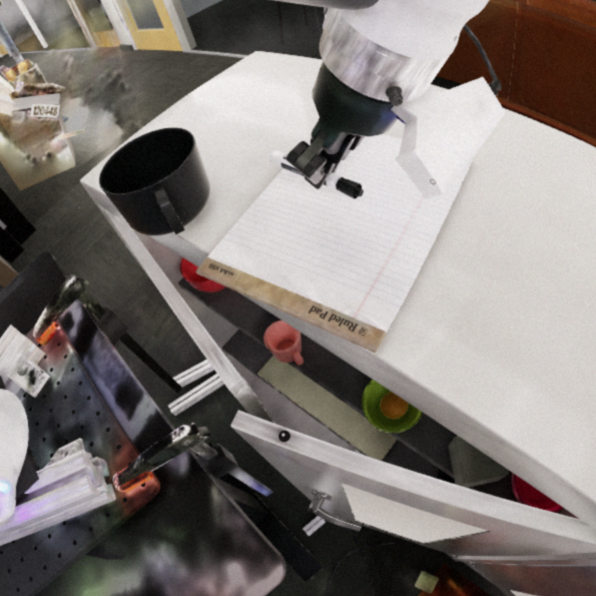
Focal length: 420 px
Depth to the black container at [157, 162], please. about 53.8 centimeters
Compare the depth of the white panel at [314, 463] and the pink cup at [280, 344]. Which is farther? the pink cup
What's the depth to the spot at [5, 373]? about 41.8 centimeters
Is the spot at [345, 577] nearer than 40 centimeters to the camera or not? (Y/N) N
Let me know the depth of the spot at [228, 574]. about 31.3 centimeters
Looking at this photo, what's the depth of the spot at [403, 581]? about 106.3 centimeters
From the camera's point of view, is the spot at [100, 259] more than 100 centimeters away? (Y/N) Y
